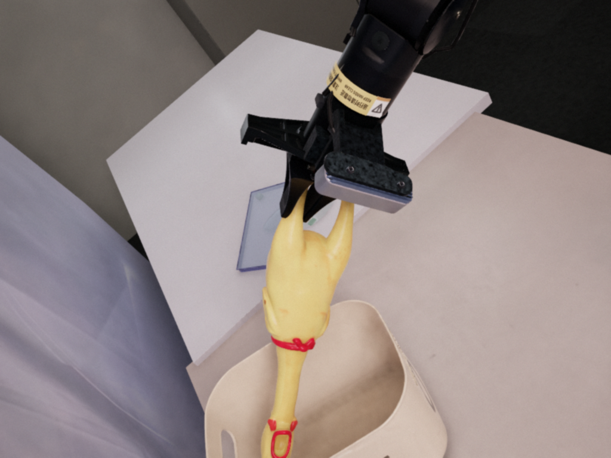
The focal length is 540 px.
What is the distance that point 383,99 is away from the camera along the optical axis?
435mm

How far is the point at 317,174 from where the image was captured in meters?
0.43

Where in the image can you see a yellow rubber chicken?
(290, 322)

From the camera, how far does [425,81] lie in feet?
3.74

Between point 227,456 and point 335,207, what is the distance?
467 millimetres

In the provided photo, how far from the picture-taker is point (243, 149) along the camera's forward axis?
1.39 meters

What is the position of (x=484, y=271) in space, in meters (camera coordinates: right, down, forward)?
(0.250, 0.059, 0.758)

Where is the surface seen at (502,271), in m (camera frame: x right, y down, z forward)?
(0.269, 0.058, 0.741)

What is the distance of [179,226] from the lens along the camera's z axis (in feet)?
4.25

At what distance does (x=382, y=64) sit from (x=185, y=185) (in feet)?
3.55

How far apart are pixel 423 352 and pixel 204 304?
1.543ft

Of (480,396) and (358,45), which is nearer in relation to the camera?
(358,45)

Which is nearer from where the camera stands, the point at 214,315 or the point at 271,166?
the point at 214,315

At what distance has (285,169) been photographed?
1208 mm

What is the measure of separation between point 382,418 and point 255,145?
2.764 ft

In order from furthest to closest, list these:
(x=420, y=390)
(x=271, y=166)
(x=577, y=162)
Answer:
(x=271, y=166) → (x=577, y=162) → (x=420, y=390)

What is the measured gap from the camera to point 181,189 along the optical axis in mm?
1425

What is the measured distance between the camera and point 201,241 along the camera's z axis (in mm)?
1198
